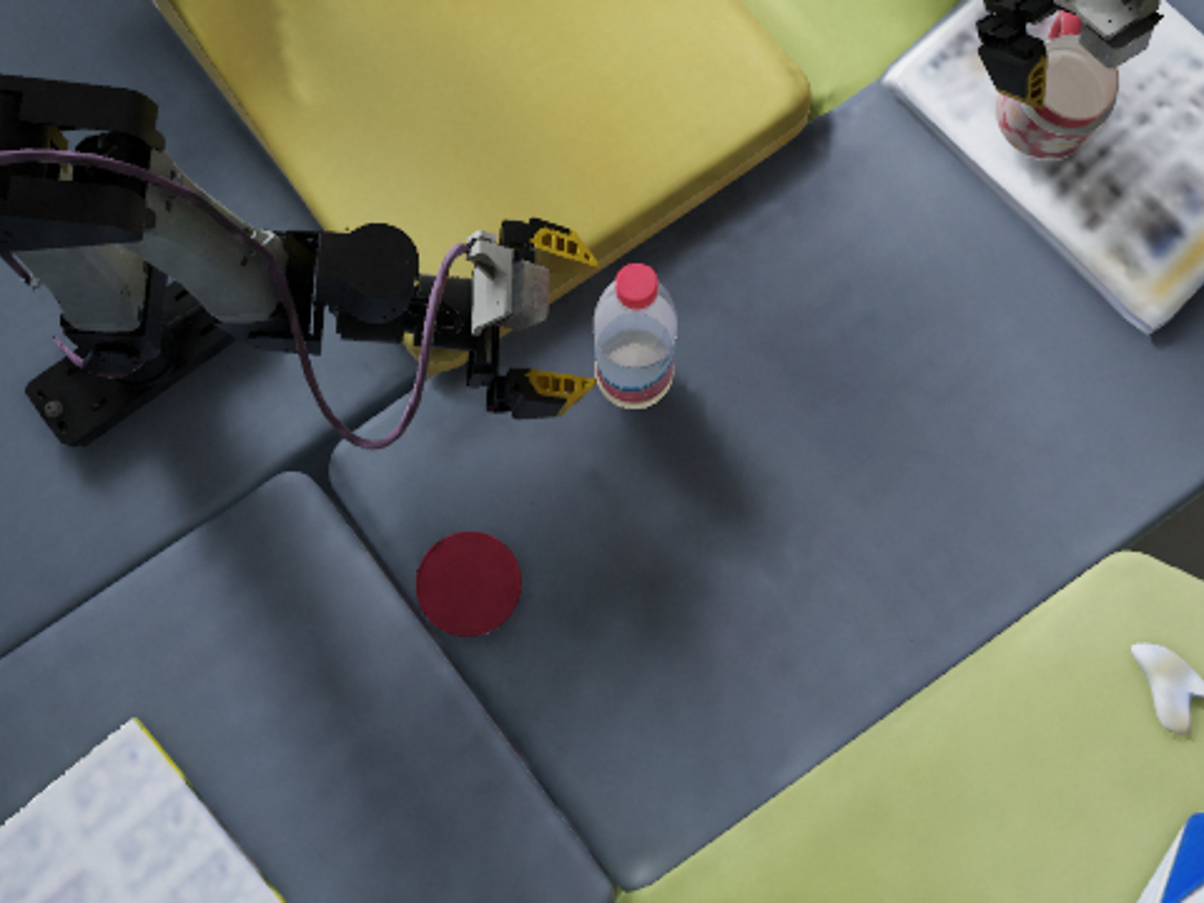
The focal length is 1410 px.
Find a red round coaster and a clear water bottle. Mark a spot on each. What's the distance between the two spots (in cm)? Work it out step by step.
Red round coaster: pixel (470, 595), depth ~ 119.8 cm
Clear water bottle: pixel (630, 332), depth ~ 106.3 cm
Offset across the image ~ 25.2 cm
Depth offset = 119.8 - 106.3 = 13.5 cm
Total distance = sqrt(offset across the image**2 + depth offset**2) = sqrt(25.2**2 + 13.5**2) = 28.6 cm
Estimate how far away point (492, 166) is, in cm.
124.9
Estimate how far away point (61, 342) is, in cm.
121.8
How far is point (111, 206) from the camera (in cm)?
84.1
